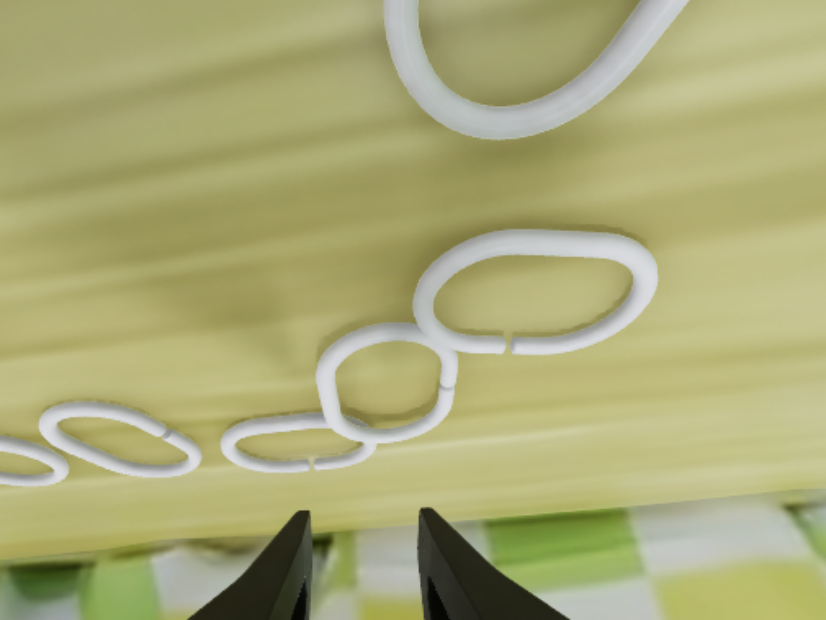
<question>Measure the sideways offset of the white plastic ring @ column 408, row 334 from the jaws.</question>
<answer>The side-to-side move that centers the gripper on the white plastic ring @ column 408, row 334 is 1.1 cm right.</answer>
<question>Should the hand be moved left or right to match up with point column 797, row 584?</question>
<answer>Horizontally, point column 797, row 584 is offset from the gripper to the right.</answer>
<question>Which direction, left or right, aligns the end effector with point column 125, row 589?</question>
<answer>Horizontally, point column 125, row 589 is offset from the gripper to the left.</answer>
<question>In the image seen by the wrist camera, must the arm shift upward or downward to aim at the white plastic ring @ column 408, row 334?</question>
<answer>To line up on the white plastic ring @ column 408, row 334, the camera view shows the gripper should go up.</answer>
